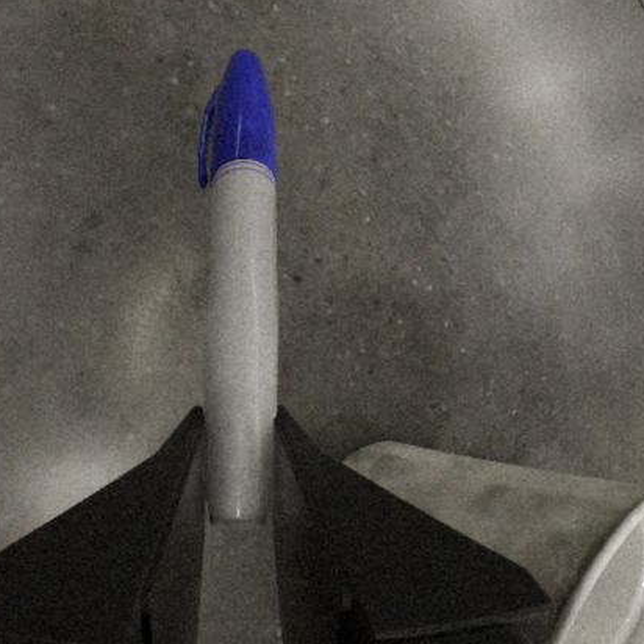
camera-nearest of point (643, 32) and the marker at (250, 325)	marker at (250, 325)
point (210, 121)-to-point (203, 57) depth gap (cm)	6.6
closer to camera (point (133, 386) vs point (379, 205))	point (133, 386)
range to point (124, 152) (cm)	21.3
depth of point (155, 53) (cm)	21.7
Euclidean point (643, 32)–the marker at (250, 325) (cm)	44.3
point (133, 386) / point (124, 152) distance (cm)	9.1
